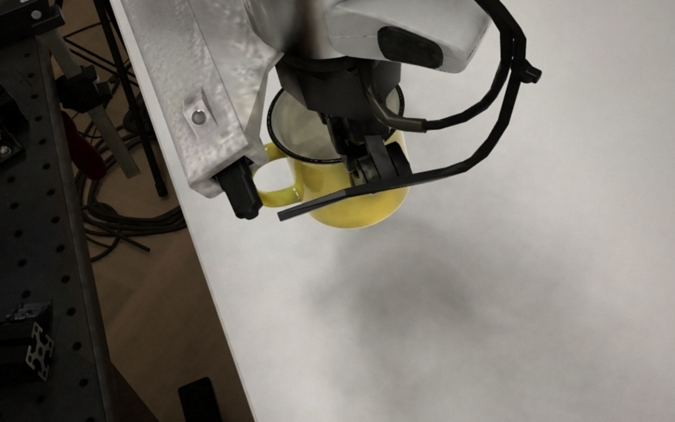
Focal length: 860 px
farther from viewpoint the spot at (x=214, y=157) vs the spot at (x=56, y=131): spot at (x=56, y=131)
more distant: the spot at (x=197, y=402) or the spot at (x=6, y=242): spot at (x=197, y=402)
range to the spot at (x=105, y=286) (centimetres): 165
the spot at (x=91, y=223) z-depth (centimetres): 173
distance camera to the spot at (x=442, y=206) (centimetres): 73
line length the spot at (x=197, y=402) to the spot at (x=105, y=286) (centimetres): 39
